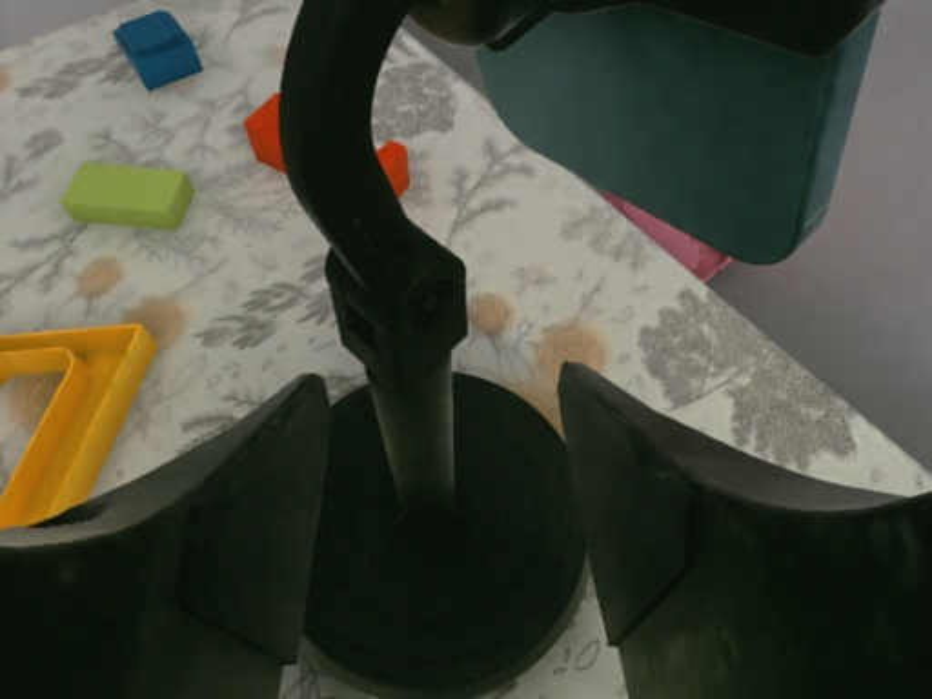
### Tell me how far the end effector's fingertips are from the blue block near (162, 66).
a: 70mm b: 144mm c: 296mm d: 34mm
c

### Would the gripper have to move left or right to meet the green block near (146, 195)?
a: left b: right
a

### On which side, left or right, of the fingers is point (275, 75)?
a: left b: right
a

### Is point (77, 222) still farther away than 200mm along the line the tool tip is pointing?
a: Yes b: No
b

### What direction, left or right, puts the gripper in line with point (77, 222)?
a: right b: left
b

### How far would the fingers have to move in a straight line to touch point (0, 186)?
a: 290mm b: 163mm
a

